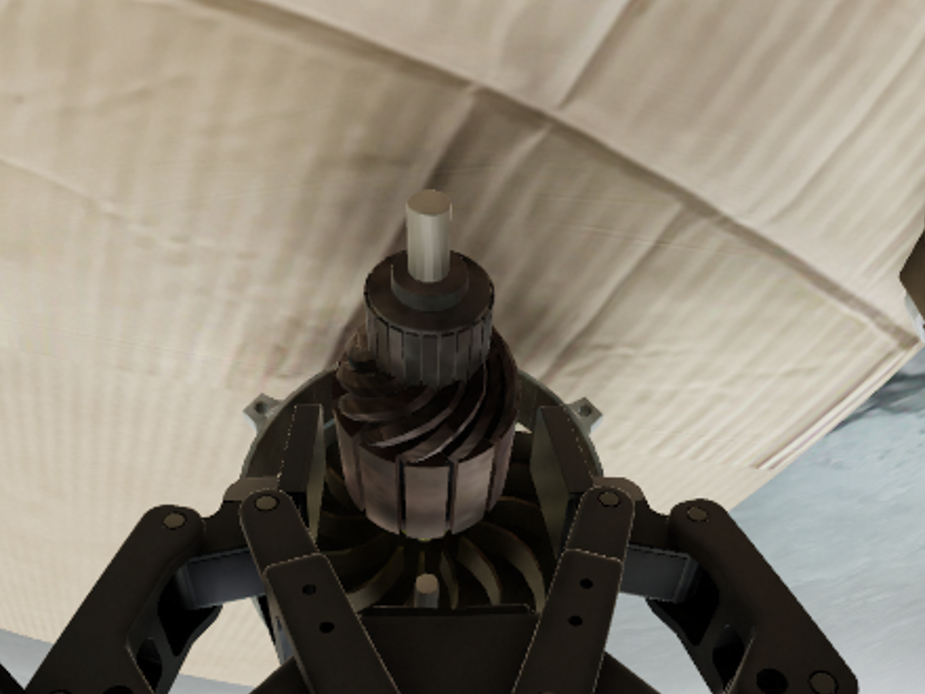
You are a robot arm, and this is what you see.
**Question:** Should you shift left or right to be lined up with point 91,135?
**Answer:** left

**Question:** Should you shift left or right to be lined up with point 202,131?
**Answer:** left

**Question:** What's the approach-axis offset to point 91,135 from the fingertips (millimetres)?
**Answer:** 12 millimetres

**Question:** How far in front of the tool tip does point 202,131 sit along the tool axis, ignoring sideways offset (millimetres)?
**Answer:** 12 millimetres

